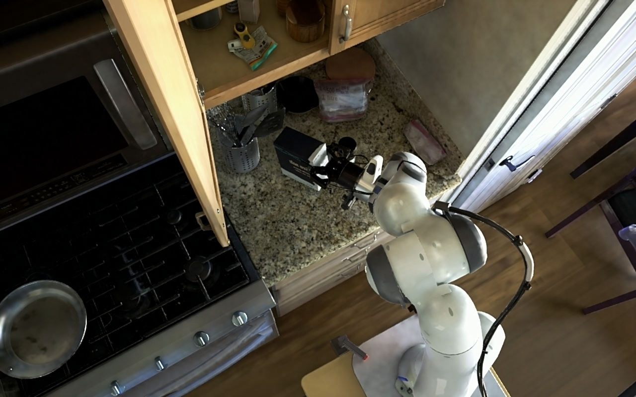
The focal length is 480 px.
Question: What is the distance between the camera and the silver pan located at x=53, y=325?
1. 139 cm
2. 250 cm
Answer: 1

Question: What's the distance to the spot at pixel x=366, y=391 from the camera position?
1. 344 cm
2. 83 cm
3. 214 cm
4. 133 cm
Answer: 4

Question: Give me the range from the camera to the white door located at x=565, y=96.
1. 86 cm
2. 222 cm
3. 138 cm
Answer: 3

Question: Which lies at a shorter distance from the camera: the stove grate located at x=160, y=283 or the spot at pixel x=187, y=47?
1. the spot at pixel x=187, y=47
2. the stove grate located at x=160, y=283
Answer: 1

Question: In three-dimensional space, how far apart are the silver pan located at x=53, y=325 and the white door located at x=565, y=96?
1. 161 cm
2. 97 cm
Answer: 1

